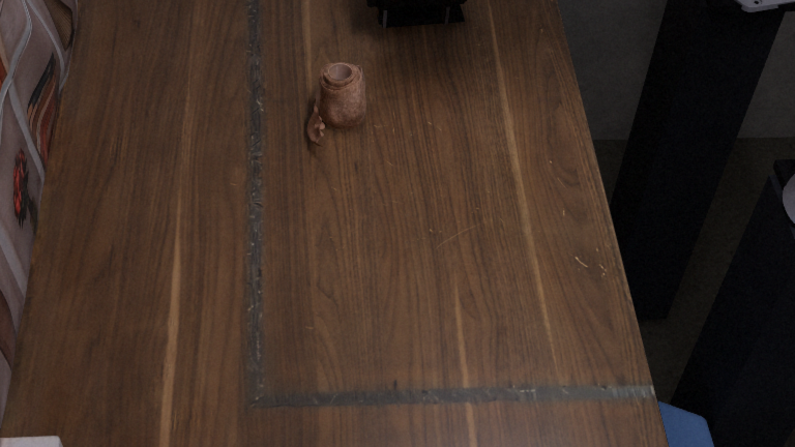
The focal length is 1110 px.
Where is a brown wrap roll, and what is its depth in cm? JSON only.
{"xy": [345, 97], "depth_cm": 150.6}
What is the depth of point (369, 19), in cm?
170.8
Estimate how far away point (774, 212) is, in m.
1.52
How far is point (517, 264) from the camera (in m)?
1.41
